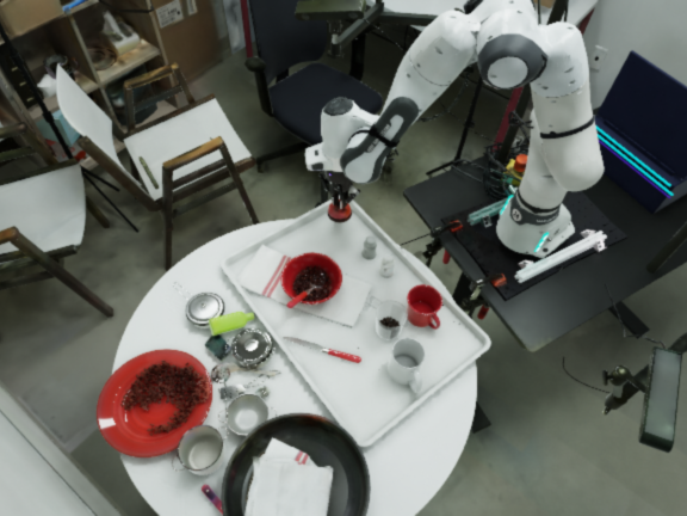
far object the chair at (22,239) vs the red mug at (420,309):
the chair
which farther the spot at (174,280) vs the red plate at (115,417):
the spot at (174,280)
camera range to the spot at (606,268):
1.4 m
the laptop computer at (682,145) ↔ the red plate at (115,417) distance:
1.6 m
